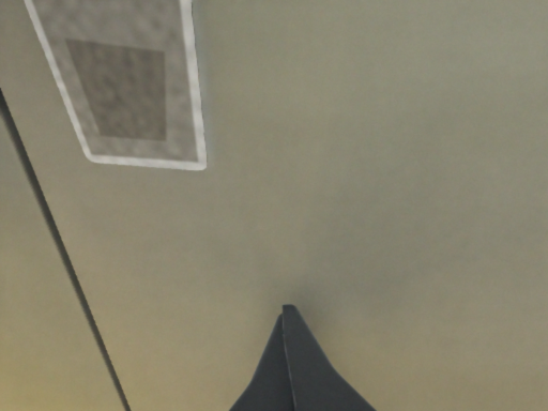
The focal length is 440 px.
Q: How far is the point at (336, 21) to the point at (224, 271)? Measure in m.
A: 0.066 m
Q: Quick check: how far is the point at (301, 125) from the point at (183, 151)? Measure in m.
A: 0.026 m
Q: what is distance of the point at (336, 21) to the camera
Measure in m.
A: 0.069 m
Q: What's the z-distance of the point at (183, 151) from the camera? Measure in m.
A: 0.092 m
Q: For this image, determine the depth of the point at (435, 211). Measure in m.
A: 0.083 m
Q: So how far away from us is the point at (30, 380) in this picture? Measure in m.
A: 0.196 m
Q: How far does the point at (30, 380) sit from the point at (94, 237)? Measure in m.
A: 0.118 m
